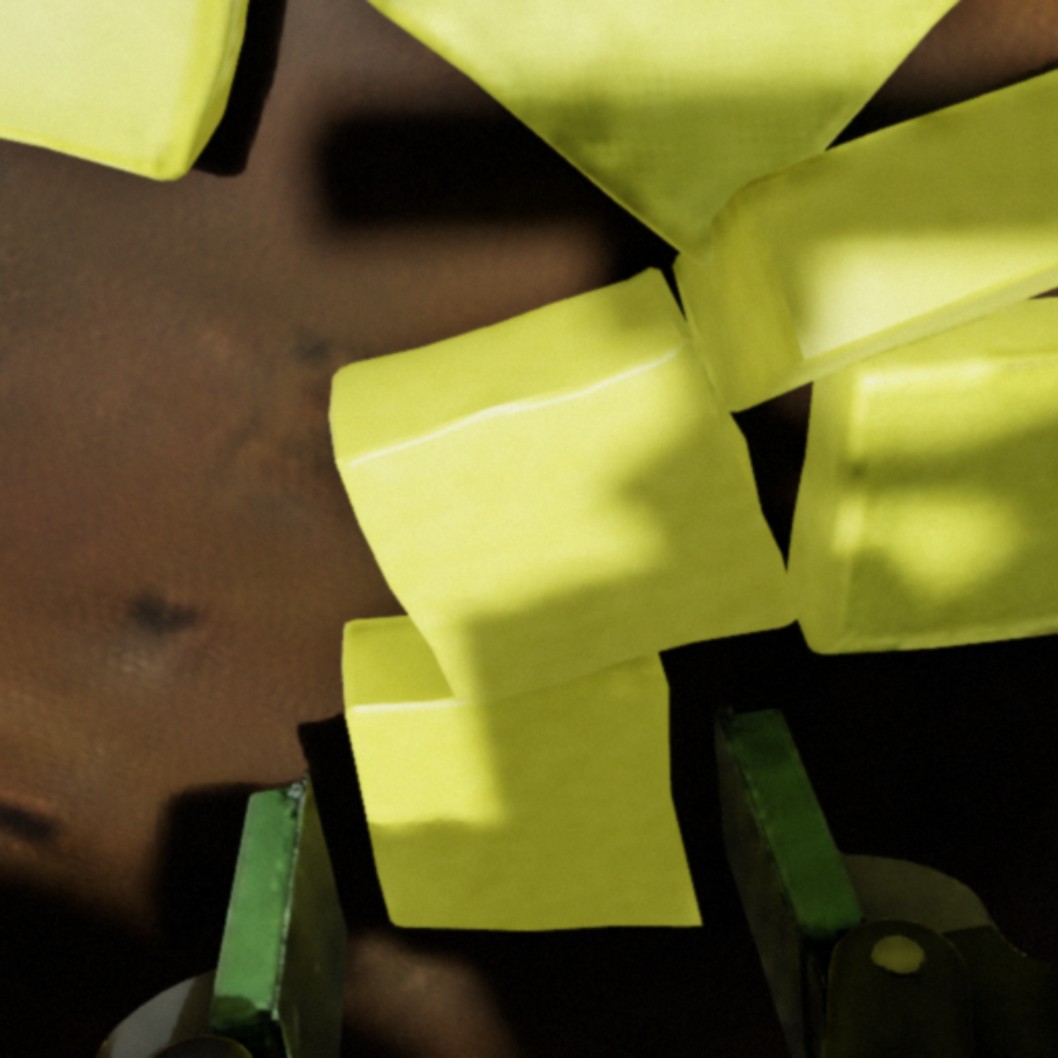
- gripper aperture needed for the yellow block @ 543,433? Tell me briefly.
- 42 millimeters or so.
- At what distance from the camera does the yellow block @ 543,433 appear? Tell me briefly.
- Approximately 132 millimeters.
